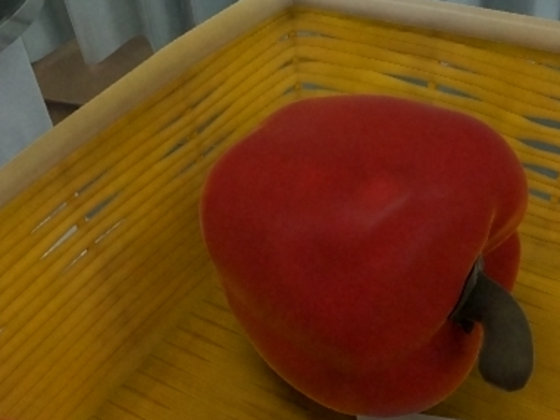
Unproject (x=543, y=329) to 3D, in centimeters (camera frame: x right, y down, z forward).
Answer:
(6.9, 3.2, 22.5)

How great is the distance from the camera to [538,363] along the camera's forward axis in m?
0.217

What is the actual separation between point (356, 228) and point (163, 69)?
9.6 cm

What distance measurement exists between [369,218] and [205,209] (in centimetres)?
4.7

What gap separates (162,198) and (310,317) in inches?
3.22

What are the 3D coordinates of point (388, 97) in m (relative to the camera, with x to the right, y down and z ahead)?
(0.025, -0.025, 0.196)

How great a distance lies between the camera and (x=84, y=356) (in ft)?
0.722

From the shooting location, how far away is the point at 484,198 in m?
0.169

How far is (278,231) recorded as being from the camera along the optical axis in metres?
0.174

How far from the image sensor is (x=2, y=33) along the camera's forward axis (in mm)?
560

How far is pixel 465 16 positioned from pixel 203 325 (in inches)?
4.40

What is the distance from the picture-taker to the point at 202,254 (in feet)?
0.814

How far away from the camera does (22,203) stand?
0.689 feet

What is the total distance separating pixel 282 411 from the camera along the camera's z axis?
214mm

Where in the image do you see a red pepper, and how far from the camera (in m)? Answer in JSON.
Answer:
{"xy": [368, 219], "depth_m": 0.163}
